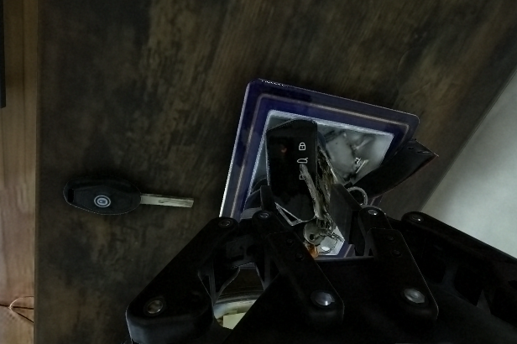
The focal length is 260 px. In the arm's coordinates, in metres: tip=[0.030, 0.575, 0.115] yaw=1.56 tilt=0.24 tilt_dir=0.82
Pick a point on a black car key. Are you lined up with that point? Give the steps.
Black car key: at (108, 195)
Where the gripper would land: (292, 183)
Gap right in the image ≈ -0.129 m
Gap up in the image ≈ -0.008 m
Image right, in the arm's axes = (cos(yaw), sin(yaw)) = (cos(1.56), sin(1.56)) = (0.011, 1.000)
Image up, in the arm's axes = (-sin(yaw), cos(yaw)) = (-1.000, 0.011)
Move = gap right × image right + gap up × image up = -0.129 × (0.011, 1.000) + (-0.008) × (-1.000, 0.011) = (0.007, -0.129) m
Goal = tip + move = (0.030, 0.575) + (0.007, -0.129) = (0.037, 0.446) m
Distance to move = √(0.007² + (-0.129)²) = 0.129 m
Lined up (within 0.02 m)? 0.129 ≥ 0.02, so no
